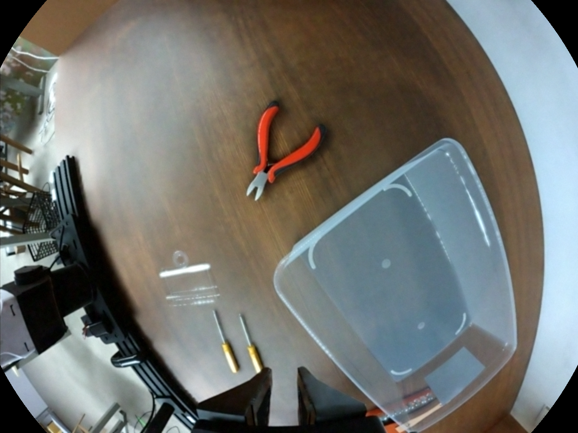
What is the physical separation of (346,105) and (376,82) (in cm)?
5.7

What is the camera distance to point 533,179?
230 mm

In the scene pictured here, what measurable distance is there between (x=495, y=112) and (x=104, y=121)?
618 millimetres

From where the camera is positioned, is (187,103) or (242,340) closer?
(187,103)

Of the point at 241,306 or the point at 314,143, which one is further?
the point at 241,306

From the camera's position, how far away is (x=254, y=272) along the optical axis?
24.8 centimetres

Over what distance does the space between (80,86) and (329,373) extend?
63.9 cm

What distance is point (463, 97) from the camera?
226 millimetres

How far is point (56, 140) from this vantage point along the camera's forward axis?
0.240 meters

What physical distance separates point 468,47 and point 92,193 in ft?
2.163

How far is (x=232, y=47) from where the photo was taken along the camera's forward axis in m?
0.228

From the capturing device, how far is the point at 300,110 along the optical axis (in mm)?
234

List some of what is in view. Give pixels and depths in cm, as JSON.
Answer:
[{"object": "red handled pliers", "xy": [300, 158], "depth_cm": 22.7}, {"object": "clear plastic container", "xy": [404, 308], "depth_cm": 24.6}]

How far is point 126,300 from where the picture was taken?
25.7cm

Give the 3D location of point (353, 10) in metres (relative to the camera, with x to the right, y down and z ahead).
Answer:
(0.094, -0.303, 0.219)

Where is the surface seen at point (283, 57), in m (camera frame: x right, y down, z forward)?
(-0.006, -0.198, 0.229)

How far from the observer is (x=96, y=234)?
250 millimetres
